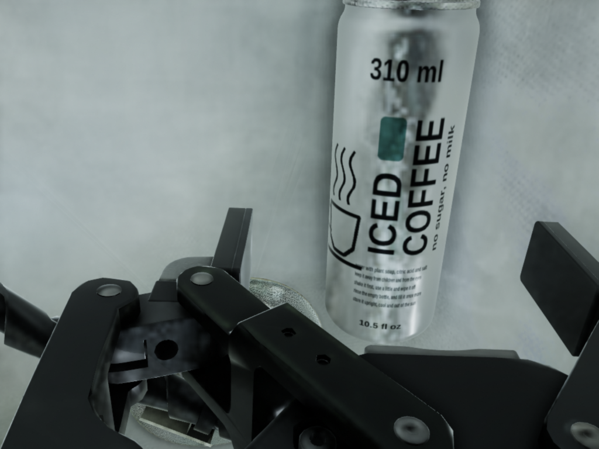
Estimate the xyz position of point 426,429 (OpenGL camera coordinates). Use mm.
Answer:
(18, -29, -73)

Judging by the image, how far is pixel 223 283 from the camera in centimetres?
11.2

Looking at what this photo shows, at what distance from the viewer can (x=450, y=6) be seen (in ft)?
0.612

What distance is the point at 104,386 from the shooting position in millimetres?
90

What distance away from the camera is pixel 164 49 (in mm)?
212

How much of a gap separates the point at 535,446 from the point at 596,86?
14.0cm

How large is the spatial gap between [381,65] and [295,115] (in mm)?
60

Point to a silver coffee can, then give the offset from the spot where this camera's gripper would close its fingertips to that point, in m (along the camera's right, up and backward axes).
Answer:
[426,107], offset (0.022, 0.046, -0.028)

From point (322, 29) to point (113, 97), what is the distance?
0.095m

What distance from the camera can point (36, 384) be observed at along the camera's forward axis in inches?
3.21

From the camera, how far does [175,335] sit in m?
0.110

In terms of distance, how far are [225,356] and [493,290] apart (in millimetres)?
160

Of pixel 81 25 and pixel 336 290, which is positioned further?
pixel 336 290

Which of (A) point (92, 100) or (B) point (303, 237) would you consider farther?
(B) point (303, 237)

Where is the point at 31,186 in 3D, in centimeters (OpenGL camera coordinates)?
(-11.2, 1.6, -21.7)

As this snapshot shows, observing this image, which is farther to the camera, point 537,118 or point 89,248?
point 89,248

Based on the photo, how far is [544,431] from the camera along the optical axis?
0.077 metres

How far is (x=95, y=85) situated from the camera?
209mm
